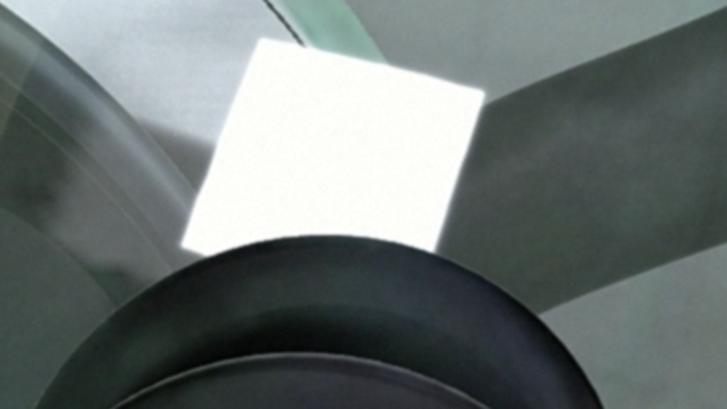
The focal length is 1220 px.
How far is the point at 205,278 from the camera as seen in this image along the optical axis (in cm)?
11.2

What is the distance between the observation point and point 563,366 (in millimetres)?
111

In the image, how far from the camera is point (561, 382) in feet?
0.362

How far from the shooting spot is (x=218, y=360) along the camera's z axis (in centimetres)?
10.8

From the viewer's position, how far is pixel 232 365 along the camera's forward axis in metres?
0.083

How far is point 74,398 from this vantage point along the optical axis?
4.40 inches
